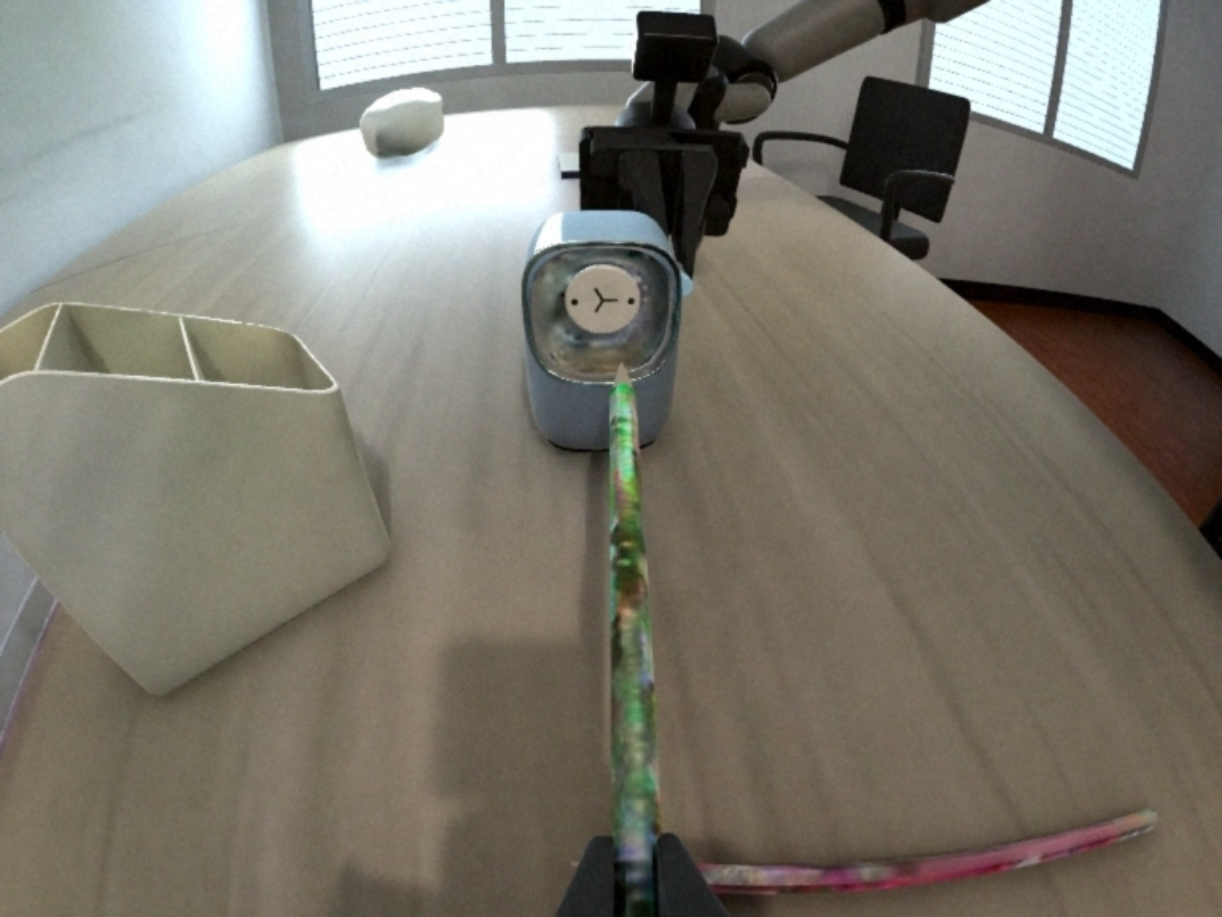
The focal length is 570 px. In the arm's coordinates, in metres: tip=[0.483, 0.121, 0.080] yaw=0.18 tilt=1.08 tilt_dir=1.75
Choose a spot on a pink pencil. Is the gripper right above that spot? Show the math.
Pink pencil: at (850, 874)
Where the gripper would land: (624, 891)
Offset right in the picture ≈ 0.056 m
Offset up in the picture ≈ -0.002 m
Picture right, in the arm's axes = (cos(yaw), sin(yaw)) = (cos(0.18), sin(0.18)) = (0.984, 0.179)
Picture up, in the arm's axes = (-sin(yaw), cos(yaw)) = (-0.179, 0.984)
Move = offset right × picture right + offset up × picture up = 0.056 × (0.984, 0.179) + (-0.002) × (-0.179, 0.984) = (0.055, 0.008) m
New position = tip + move = (0.483, 0.121) + (0.055, 0.008) = (0.538, 0.129) m
Distance to move = √(0.055² + 0.008²) = 0.056 m
Lined up (within 0.02 m)? 0.056 ≥ 0.02, so no
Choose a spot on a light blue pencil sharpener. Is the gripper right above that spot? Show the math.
Light blue pencil sharpener: at (583, 314)
Where the gripper would land: (624, 891)
Offset right in the picture ≈ -0.013 m
Offset up in the picture ≈ 0.166 m
Picture right, in the arm's axes = (cos(yaw), sin(yaw)) = (cos(0.18), sin(0.18)) = (0.984, 0.179)
Picture up, in the arm's axes = (-sin(yaw), cos(yaw)) = (-0.179, 0.984)
Move = offset right × picture right + offset up × picture up = -0.013 × (0.984, 0.179) + 0.166 × (-0.179, 0.984) = (-0.043, 0.161) m
New position = tip + move = (0.483, 0.121) + (-0.043, 0.161) = (0.440, 0.282) m
Distance to move = √((-0.043)² + 0.161²) = 0.167 m
Lined up (within 0.02 m)? 0.167 ≥ 0.02, so no
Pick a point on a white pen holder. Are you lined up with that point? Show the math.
White pen holder: at (241, 437)
Where the gripper would land: (624, 891)
Offset right in the picture ≈ -0.102 m
Offset up in the picture ≈ 0.087 m
Picture right, in the arm's axes = (cos(yaw), sin(yaw)) = (cos(0.18), sin(0.18)) = (0.984, 0.179)
Picture up, in the arm's axes = (-sin(yaw), cos(yaw)) = (-0.179, 0.984)
Move = offset right × picture right + offset up × picture up = -0.102 × (0.984, 0.179) + 0.087 × (-0.179, 0.984) = (-0.116, 0.067) m
New position = tip + move = (0.483, 0.121) + (-0.116, 0.067) = (0.367, 0.188) m
Distance to move = √((-0.116)² + 0.067²) = 0.134 m
Lined up (within 0.02 m)? 0.134 ≥ 0.02, so no
